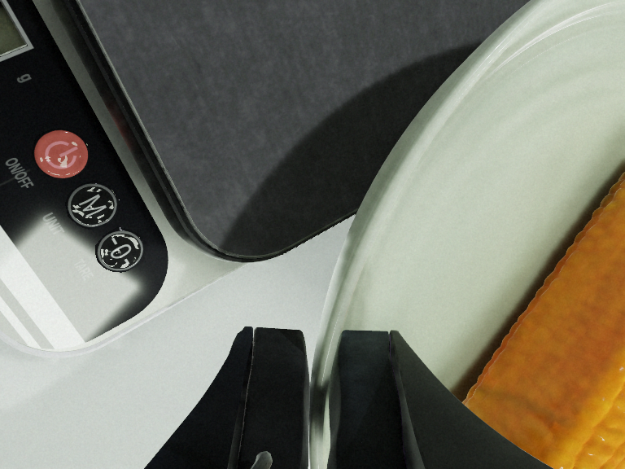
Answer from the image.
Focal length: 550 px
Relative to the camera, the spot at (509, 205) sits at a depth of 14.1 cm.
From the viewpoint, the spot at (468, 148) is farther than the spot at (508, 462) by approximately 6.1 cm.
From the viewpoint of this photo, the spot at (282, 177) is 14.3 cm away.
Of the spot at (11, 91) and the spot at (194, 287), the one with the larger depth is the spot at (194, 287).
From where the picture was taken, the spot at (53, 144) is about 12.9 cm away.
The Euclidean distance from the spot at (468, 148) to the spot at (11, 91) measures 10.4 cm.
